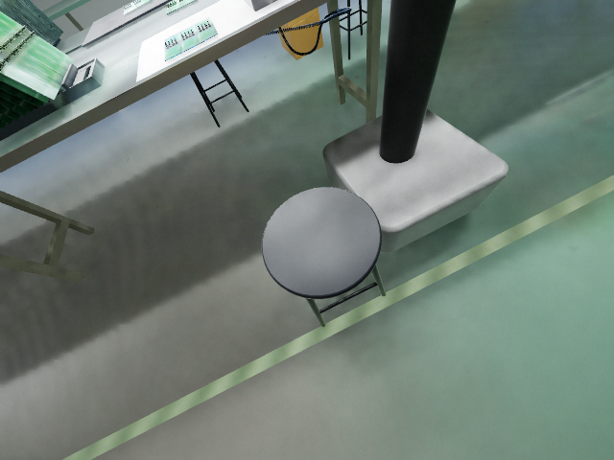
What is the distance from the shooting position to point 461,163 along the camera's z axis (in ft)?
2.305

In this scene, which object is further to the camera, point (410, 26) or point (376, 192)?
point (376, 192)

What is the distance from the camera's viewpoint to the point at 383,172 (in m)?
0.764

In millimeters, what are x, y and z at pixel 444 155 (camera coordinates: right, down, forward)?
(492, -266, 733)

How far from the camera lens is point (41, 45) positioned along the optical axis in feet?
1.719

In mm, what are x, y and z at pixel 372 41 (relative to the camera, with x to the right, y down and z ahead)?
(276, -791, 860)

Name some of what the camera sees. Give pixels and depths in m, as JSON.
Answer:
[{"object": "green circuit board", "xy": [187, 42], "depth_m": 0.489}, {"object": "white sheet", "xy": [153, 59], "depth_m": 0.509}, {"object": "stool", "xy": [342, 231], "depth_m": 0.492}]

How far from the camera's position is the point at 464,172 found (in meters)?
0.685

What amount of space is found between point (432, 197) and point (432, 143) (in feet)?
0.820

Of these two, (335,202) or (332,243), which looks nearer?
(332,243)

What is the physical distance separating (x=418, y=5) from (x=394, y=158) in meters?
0.404

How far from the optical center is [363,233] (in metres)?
0.476

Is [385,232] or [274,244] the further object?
[385,232]

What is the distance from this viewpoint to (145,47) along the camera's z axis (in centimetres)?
57.7

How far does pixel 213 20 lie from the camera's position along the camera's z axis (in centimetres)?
53.6

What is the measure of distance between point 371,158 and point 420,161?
0.569ft

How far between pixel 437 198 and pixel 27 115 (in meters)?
1.128

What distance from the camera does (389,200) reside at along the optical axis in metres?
0.706
